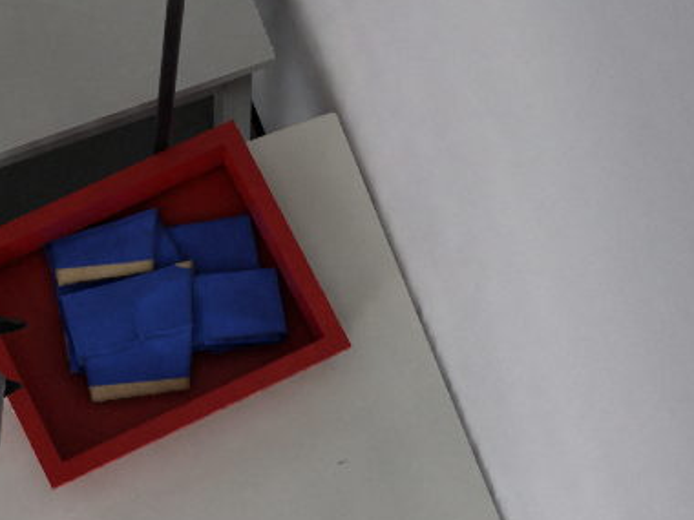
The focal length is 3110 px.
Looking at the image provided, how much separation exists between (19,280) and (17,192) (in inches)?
32.99

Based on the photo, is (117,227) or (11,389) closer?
(11,389)

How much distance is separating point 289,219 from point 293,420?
236mm

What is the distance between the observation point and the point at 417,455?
346.7 cm

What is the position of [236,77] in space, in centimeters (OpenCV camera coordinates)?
(-12.8, -21.1, 360.3)

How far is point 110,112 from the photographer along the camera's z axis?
11.689ft

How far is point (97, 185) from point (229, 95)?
25.9 cm

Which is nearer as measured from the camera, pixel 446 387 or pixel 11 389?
pixel 11 389

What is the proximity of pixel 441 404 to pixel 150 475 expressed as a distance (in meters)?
0.334

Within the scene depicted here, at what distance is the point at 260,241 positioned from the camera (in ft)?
11.580

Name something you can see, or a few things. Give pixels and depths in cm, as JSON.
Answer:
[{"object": "tub", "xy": [48, 395], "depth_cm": 346.7}]

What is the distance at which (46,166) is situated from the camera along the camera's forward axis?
4.343 metres

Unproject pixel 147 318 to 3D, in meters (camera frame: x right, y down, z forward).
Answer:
(-0.223, 0.065, 3.465)

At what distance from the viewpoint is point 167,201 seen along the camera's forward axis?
3539mm

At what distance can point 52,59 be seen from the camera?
3.579 m

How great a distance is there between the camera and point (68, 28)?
359.1 cm

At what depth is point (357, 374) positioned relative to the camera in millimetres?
3492
